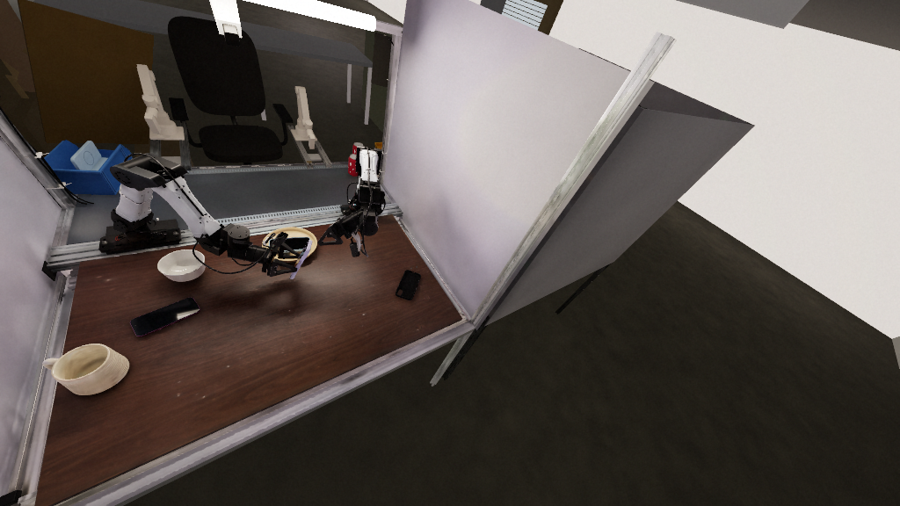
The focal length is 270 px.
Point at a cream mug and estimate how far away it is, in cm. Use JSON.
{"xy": [79, 368], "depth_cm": 70.0}
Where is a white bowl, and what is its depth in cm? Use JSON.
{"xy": [170, 264], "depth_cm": 93.1}
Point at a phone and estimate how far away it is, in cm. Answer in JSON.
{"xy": [171, 315], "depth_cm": 84.6}
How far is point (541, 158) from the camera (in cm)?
78.1
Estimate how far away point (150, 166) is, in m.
0.759
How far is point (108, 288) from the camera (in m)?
0.857
